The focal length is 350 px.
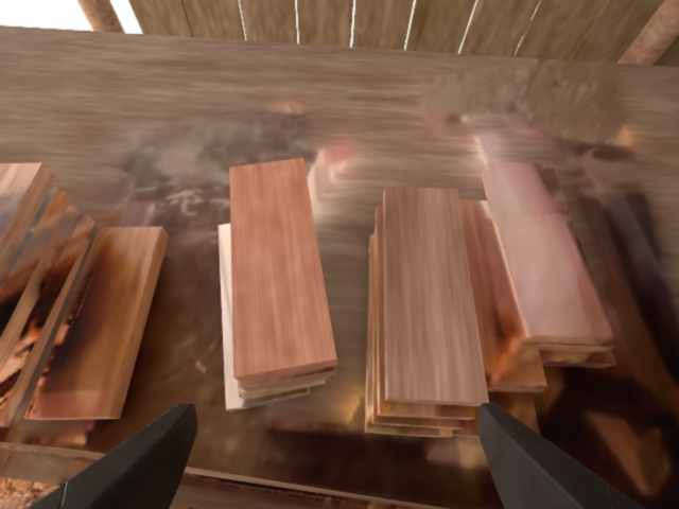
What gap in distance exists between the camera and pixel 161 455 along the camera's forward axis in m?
0.09

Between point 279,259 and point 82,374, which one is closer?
point 279,259

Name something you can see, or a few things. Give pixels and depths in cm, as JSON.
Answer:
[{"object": "reddish plank", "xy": [281, 238], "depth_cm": 29.4}, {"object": "orange-brown plank", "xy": [115, 270], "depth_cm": 36.8}]

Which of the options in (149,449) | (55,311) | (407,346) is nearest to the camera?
(149,449)

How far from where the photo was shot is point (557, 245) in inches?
13.15

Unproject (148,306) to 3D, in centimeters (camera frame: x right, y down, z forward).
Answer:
(-20.1, 5.5, 36.3)

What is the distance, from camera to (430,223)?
324mm

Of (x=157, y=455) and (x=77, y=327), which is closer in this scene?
(x=157, y=455)

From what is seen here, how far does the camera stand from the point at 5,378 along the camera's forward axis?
0.992ft

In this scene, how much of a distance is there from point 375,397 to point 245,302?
13.1 centimetres

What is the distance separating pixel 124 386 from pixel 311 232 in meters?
0.23

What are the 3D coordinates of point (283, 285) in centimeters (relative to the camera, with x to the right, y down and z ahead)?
(-4.4, 2.5, 27.2)

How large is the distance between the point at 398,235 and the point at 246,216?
0.14 m

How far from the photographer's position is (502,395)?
304mm

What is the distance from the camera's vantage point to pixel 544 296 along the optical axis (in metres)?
0.31

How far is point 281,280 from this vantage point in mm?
274

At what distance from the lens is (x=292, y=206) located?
0.31 meters

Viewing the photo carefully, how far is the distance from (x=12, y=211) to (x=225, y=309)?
0.673 ft
